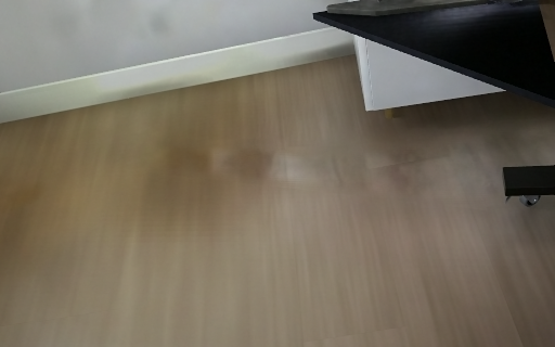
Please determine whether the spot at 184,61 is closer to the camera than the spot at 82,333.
no

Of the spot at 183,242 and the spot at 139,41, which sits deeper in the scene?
the spot at 139,41

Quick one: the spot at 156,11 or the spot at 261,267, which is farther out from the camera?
The spot at 156,11 is more distant.

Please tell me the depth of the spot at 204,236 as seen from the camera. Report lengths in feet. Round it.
It's 6 feet away.

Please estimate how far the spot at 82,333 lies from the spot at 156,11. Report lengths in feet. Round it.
The distance is about 3 feet.

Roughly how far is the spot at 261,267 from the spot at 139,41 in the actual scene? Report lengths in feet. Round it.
approx 3 feet

